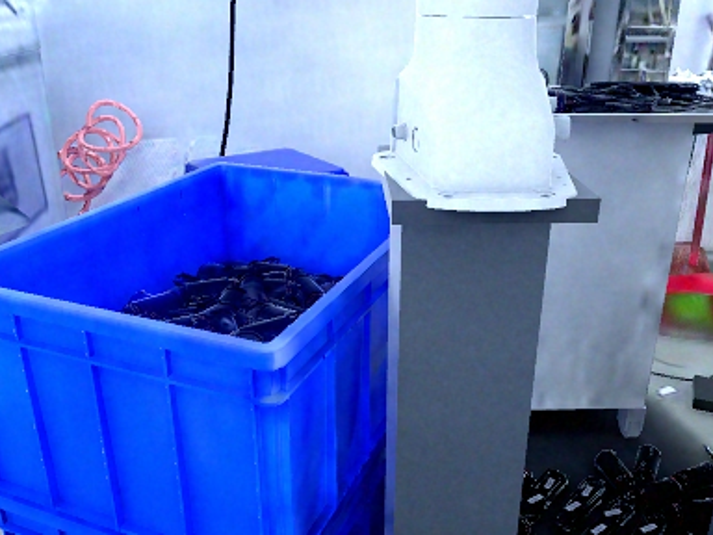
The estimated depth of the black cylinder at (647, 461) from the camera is 1.3 m.
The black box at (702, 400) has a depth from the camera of 1.5 m.
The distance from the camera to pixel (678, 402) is 1.6 m.
